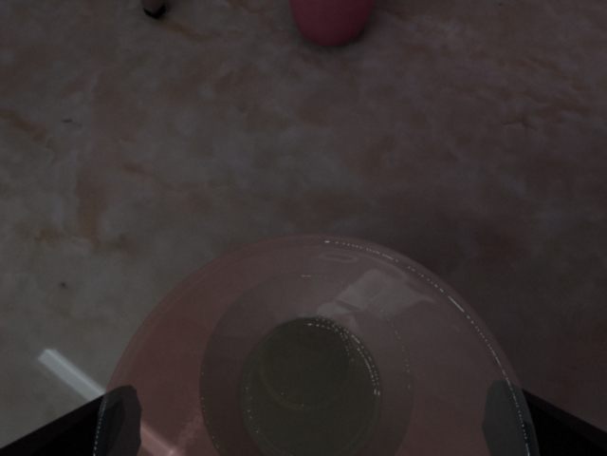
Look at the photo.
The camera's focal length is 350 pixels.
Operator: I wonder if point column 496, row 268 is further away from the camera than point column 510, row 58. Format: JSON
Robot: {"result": false}
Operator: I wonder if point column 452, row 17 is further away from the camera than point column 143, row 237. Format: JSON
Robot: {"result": true}
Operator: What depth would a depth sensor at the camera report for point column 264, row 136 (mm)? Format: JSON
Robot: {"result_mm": 270}
